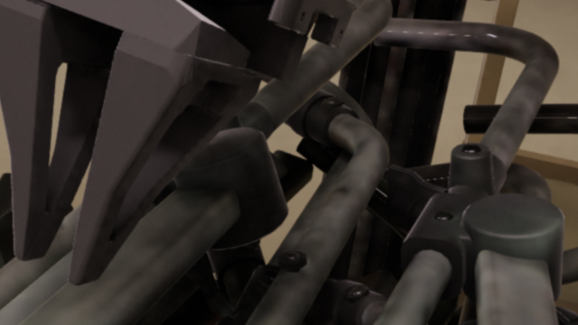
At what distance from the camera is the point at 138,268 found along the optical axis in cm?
35.4

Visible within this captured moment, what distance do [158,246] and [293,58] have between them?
0.091 m

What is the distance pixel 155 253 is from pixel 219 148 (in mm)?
70

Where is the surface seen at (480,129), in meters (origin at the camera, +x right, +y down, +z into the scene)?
(0.125, -0.021, 0.719)

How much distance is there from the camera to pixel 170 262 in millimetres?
365

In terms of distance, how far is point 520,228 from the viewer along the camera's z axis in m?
0.431

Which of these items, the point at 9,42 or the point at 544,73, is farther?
the point at 544,73

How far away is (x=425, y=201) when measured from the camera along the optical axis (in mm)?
499

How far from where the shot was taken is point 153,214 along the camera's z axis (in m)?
0.397

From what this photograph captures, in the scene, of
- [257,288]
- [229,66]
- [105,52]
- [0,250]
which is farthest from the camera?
[0,250]

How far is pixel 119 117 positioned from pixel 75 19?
3.5 centimetres

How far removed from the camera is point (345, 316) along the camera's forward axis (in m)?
0.543

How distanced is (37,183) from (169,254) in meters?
0.076

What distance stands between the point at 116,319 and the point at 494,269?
0.157 metres

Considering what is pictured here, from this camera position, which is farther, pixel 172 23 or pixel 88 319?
pixel 88 319

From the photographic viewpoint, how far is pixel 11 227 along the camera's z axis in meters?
0.643

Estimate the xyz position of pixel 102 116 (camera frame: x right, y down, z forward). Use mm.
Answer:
(-49, -12, 280)

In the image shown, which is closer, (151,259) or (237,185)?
(151,259)

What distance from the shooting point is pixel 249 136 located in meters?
0.424

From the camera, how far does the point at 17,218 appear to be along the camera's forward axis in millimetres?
304

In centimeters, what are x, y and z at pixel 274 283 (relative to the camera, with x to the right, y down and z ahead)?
(-0.6, 4.9, 43.8)

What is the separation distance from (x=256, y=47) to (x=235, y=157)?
10.4 cm

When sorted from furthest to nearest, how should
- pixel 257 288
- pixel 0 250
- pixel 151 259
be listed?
pixel 0 250 → pixel 257 288 → pixel 151 259
